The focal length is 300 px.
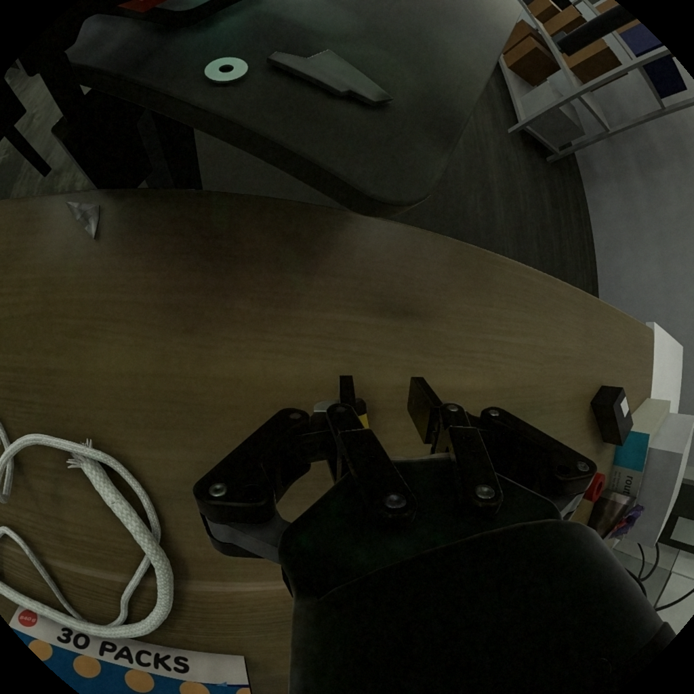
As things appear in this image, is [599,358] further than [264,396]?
Yes

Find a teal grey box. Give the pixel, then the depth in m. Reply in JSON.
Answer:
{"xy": [624, 455], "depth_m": 0.374}

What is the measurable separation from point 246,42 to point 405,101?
0.276 feet

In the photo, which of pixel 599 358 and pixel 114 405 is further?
pixel 599 358

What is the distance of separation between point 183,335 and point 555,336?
1.192 feet

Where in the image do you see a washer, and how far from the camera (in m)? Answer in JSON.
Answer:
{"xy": [225, 78], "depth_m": 0.081}

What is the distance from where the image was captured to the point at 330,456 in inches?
4.75

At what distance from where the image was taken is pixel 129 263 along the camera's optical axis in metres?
0.15

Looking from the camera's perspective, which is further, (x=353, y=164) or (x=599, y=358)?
(x=599, y=358)

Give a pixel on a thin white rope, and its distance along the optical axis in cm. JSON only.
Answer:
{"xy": [120, 470], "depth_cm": 14.1}

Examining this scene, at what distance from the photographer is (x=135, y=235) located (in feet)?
0.50

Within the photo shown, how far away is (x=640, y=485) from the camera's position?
0.34m

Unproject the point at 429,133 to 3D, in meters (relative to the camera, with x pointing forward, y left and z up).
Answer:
(0.117, -0.040, 0.103)

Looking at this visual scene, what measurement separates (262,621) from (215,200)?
336 mm

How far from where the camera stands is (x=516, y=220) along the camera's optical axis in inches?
50.58

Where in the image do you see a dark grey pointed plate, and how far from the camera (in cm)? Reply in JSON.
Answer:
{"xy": [316, 68], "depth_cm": 9.2}

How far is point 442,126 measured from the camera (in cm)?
12.0

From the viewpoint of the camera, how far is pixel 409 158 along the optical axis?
4.43 inches

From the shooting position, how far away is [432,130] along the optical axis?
0.12 m

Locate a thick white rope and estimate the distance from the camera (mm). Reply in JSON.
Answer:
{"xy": [95, 477], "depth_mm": 129}

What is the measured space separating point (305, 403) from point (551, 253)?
70.43 inches

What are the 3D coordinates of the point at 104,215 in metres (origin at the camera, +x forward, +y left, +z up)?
(0.142, 0.162, 0.088)

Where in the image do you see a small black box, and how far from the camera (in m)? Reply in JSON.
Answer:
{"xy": [608, 399], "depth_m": 0.313}
